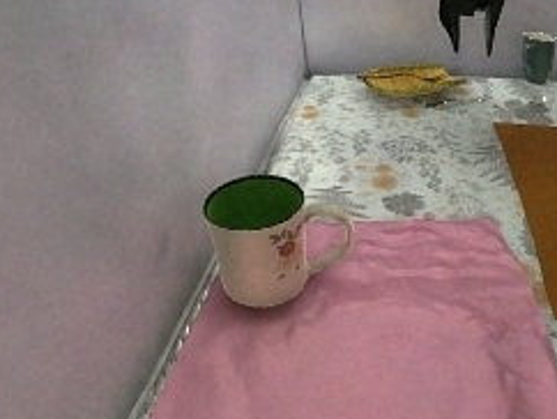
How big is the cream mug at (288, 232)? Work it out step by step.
Physical span ~ 13.7 cm
Endpoints: (216, 252), (347, 216)
Span in the image = sqrt((347 - 216)**2 + (252 - 216)**2) = 136 px
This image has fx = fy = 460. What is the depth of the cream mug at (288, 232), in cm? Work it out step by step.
Distance from the camera = focal length * physical span / span in the image = 460 * 13.7 / 136 = 46.3 cm
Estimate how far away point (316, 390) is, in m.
0.379
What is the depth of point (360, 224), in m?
0.558
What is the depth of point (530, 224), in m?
0.504
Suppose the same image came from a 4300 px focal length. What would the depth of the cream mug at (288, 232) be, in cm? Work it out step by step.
Distance from the camera = focal length * physical span / span in the image = 4300 * 13.7 / 136 = 433.2 cm
